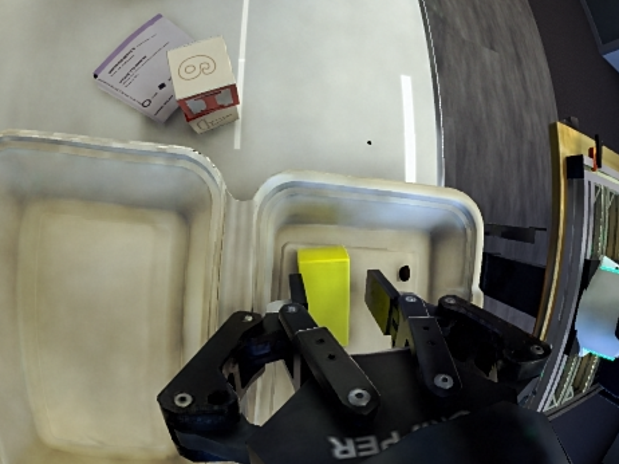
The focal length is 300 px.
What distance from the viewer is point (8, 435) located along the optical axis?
82 mm

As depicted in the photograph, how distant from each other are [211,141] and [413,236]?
0.149m

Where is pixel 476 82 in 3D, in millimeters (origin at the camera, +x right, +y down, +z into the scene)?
(823, -706, 1160)

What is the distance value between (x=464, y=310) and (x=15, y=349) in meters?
0.247

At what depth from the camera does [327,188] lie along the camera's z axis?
0.161m

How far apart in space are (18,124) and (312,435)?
0.294 meters

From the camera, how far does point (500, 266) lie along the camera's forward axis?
0.556 meters

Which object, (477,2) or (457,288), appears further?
(477,2)

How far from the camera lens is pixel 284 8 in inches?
7.12

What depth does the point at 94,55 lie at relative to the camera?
0.158 m

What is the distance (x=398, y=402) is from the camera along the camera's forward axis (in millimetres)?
72

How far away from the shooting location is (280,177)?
0.150 metres

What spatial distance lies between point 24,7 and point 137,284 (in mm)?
315

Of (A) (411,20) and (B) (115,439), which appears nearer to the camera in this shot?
(B) (115,439)

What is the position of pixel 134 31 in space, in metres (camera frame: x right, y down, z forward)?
(-0.125, -0.153, 0.160)

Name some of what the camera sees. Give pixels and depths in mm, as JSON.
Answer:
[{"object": "letter cube", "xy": [221, 118], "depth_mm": 168}]

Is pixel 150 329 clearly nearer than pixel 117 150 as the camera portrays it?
No

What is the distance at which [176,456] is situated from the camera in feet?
0.511
